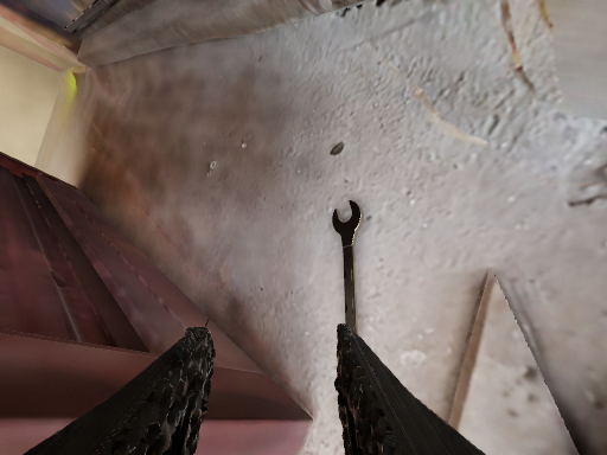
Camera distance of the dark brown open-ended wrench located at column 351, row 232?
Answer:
29.4 centimetres
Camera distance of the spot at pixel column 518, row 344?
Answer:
19.4 centimetres
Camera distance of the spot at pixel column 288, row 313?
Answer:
33.1 centimetres
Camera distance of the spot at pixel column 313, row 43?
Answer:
38.7 centimetres
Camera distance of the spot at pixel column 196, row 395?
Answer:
8.5 centimetres
